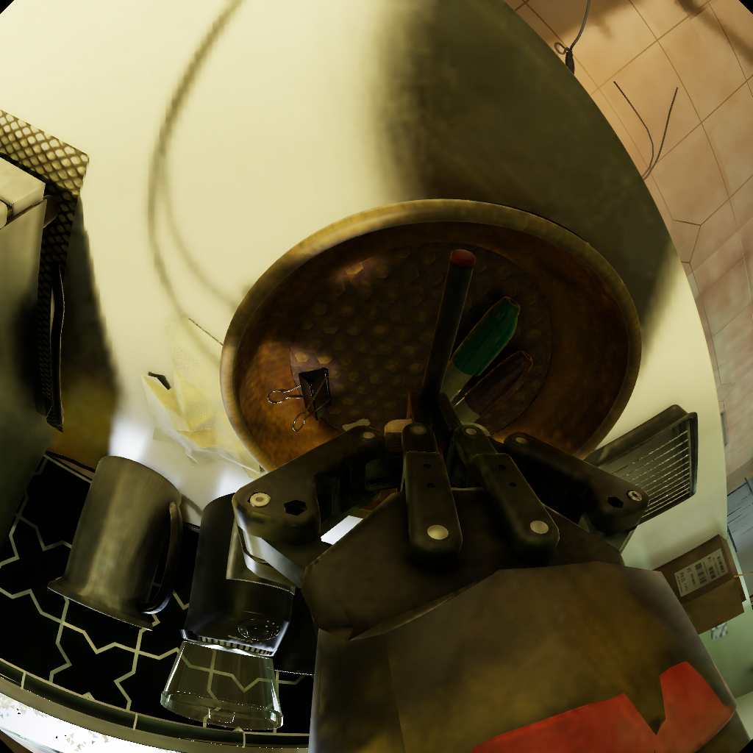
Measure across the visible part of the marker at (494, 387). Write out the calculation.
Actual size ≈ 2.0 cm
Endpoints: (485, 376), (505, 400)
Size in pixels = √((505 - 485)² + (400 - 376)²) = 31 px
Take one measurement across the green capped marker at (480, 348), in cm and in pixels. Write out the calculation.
Actual size ≈ 2.1 cm
Endpoints: (466, 337), (493, 359)
Size in pixels = √((493 - 466)² + (359 - 337)²) = 35 px
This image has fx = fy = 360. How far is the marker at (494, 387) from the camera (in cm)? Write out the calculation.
Depth = focal length · actual size / size in pixels = 360 · 2.0 / 31 = 23.2 cm
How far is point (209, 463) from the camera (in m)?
0.333
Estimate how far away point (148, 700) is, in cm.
26.1
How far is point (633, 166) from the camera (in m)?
0.140
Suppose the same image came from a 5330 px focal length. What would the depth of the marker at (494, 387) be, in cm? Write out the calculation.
Depth = focal length · actual size / size in pixels = 5330 · 2.0 / 31 = 343.9 cm
